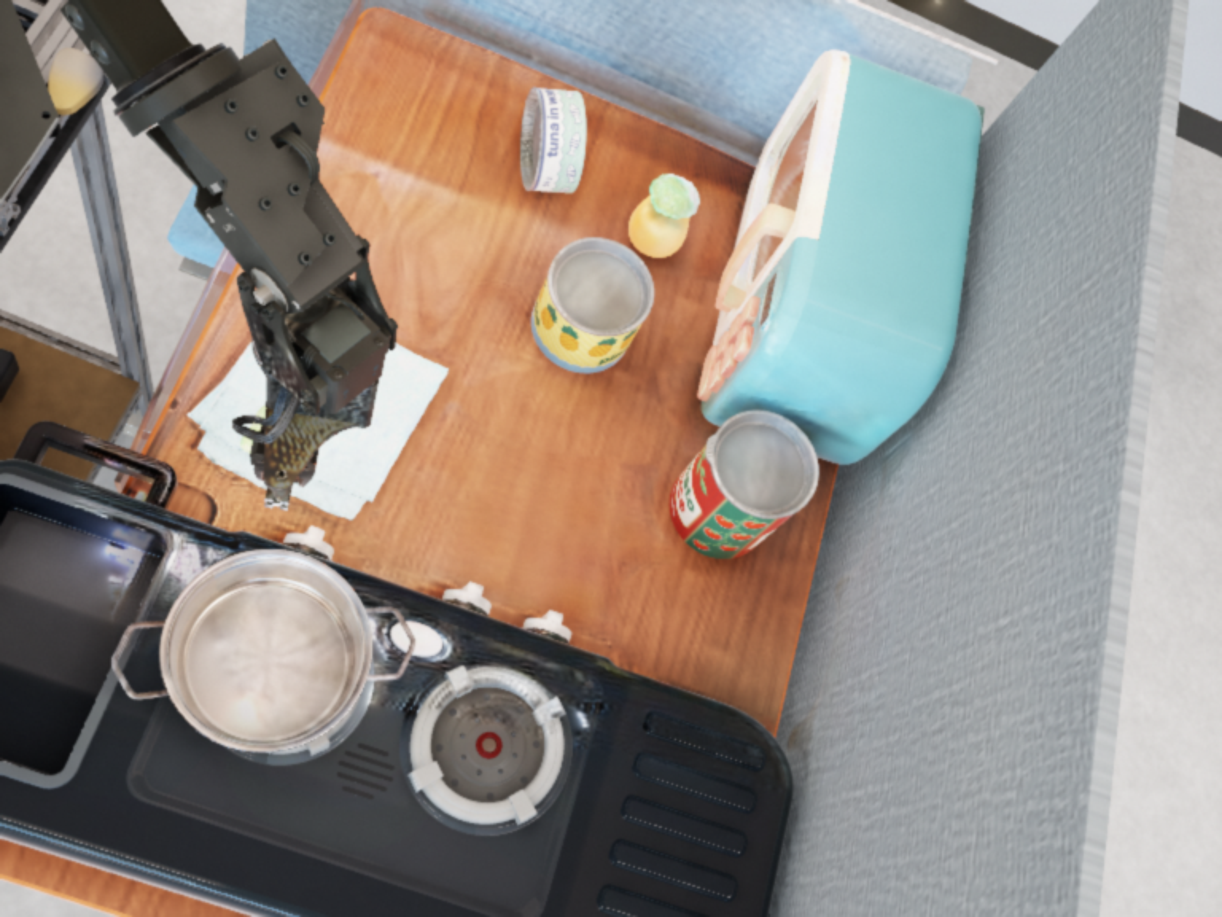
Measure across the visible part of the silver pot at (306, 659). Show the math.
Actual size ≈ 10.0 cm
Edge pixels: (202, 571), (324, 733)
Apparent size = √((324 - 202)² + (733 - 571)²) = 203 px
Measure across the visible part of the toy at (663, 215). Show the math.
Actual size ≈ 3.5 cm
Edge pixels: (639, 203), (687, 227)
Apparent size = √((687 - 639)² + (227 - 203)²) = 54 px
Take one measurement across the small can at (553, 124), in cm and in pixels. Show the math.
Actual size ≈ 6.3 cm
Edge pixels: (549, 190), (556, 89)
Apparent size = √((556 - 549)² + (190 - 89)²) = 101 px
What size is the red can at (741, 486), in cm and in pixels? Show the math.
Actual size ≈ 10.1 cm
Edge pixels: (686, 542), (800, 428)
Apparent size = √((800 - 686)² + (542 - 428)²) = 161 px
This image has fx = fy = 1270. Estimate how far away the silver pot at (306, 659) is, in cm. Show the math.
Distance = focal length × actual size / apparent size = 1270 × 10.0 / 203 = 62.6 cm
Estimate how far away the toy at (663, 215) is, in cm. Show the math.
Distance = focal length × actual size / apparent size = 1270 × 3.5 / 54 = 82.3 cm
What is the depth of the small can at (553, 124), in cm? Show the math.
Distance = focal length × actual size / apparent size = 1270 × 6.3 / 101 = 79.2 cm
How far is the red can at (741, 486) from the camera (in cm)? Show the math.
Distance = focal length × actual size / apparent size = 1270 × 10.1 / 161 = 79.7 cm
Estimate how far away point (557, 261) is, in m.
0.771
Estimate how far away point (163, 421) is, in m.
0.731
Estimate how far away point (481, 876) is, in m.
0.645
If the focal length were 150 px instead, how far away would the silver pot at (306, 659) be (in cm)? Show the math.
Distance = focal length × actual size / apparent size = 150 × 10.0 / 203 = 7.4 cm
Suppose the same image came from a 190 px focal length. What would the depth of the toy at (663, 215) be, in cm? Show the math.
Distance = focal length × actual size / apparent size = 190 × 3.5 / 54 = 12.3 cm
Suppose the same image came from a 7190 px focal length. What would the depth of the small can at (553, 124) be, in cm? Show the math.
Distance = focal length × actual size / apparent size = 7190 × 6.3 / 101 = 448.5 cm
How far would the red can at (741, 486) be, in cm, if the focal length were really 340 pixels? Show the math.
Distance = focal length × actual size / apparent size = 340 × 10.1 / 161 = 21.3 cm
